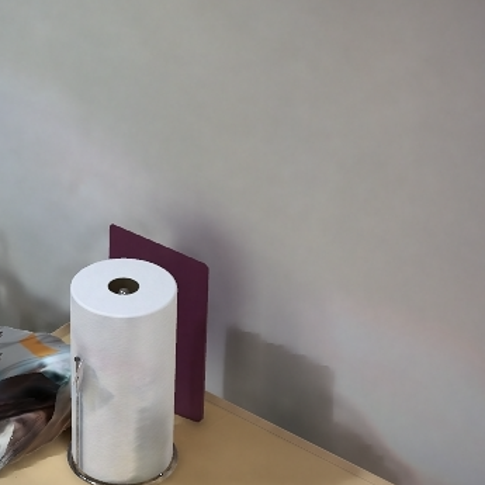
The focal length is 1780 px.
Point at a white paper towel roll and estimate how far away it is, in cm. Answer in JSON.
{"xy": [117, 377], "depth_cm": 234.1}
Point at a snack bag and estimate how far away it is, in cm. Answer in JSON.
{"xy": [18, 360], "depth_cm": 251.2}
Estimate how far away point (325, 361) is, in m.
2.530
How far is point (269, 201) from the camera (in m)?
2.477
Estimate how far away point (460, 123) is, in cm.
218.8
